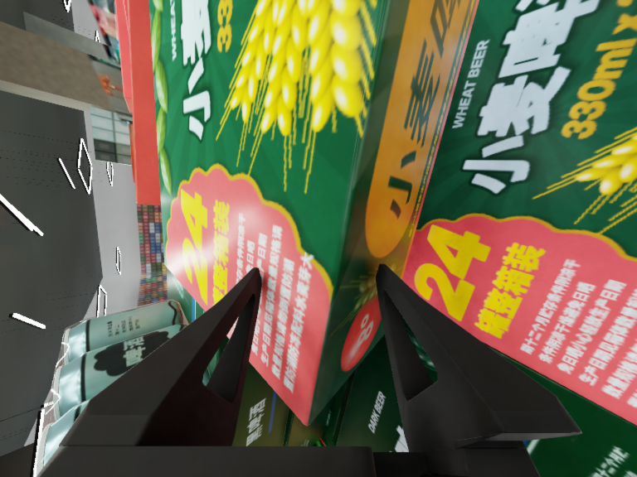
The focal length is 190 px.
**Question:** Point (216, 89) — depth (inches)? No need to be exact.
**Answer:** 5

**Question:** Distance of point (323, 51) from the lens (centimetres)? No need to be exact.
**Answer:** 8

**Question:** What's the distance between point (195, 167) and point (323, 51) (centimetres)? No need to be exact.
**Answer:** 14

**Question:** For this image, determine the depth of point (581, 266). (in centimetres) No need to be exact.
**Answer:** 16

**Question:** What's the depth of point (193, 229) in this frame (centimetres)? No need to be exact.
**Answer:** 19

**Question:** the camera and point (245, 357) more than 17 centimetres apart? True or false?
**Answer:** False

